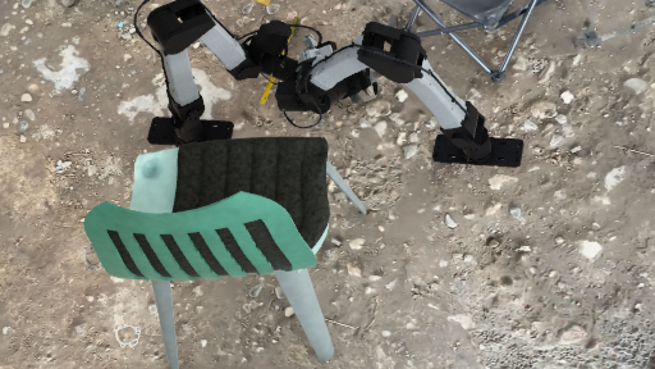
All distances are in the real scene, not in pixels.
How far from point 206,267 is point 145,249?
0.133 metres

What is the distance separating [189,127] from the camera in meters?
4.665

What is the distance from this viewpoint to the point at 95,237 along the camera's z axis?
4.024 meters

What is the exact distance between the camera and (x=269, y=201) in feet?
12.755

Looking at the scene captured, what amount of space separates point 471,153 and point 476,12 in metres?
0.317

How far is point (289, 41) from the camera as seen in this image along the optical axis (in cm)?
481.3

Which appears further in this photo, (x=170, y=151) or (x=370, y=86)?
(x=370, y=86)

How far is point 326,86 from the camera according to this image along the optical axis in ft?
14.474

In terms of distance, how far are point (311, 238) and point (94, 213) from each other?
492mm

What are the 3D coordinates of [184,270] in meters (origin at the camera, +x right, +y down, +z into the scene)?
(-0.288, 0.175, 4.127)

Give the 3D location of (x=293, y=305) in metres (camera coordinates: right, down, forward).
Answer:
(-0.071, 0.253, 4.267)

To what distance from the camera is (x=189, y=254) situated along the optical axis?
4020 millimetres

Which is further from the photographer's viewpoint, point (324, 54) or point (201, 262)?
point (324, 54)

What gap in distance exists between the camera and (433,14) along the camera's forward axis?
15.191 ft

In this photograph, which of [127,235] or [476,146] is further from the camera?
[476,146]

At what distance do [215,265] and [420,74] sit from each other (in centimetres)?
60.9

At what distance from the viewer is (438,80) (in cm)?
435.1
